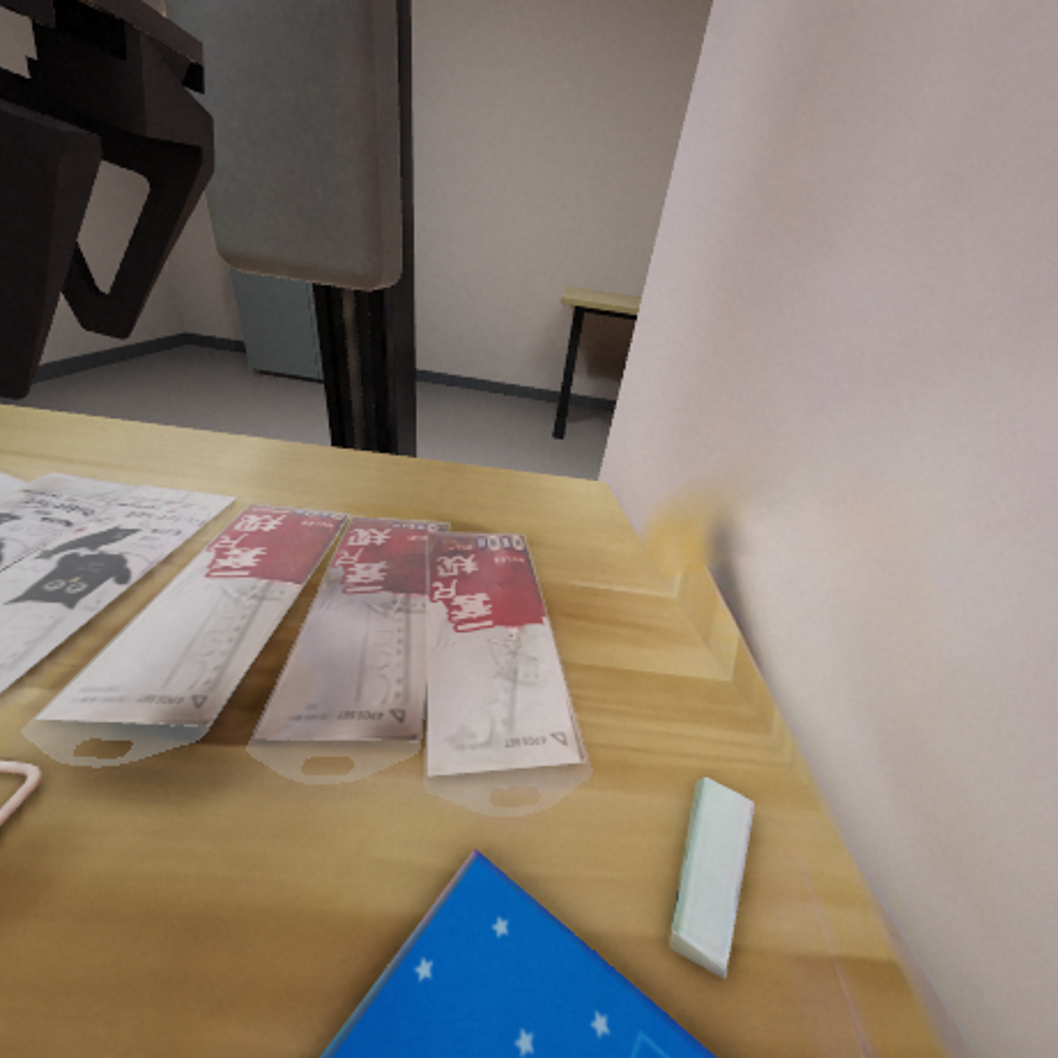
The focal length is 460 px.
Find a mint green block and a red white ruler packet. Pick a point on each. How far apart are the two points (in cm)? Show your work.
Mint green block: pixel (711, 930), depth ≈ 17.9 cm
Red white ruler packet: pixel (516, 707), depth ≈ 25.7 cm
Offset in the image plane ≈ 9.8 cm
Depth offset = 25.7 - 17.9 = 7.8 cm
Total distance = √(offset in the image plane² + depth offset²) = √(9.8² + 7.8²) = 12.5 cm
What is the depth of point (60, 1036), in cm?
14.2
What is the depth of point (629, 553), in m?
0.41
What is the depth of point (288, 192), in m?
0.42
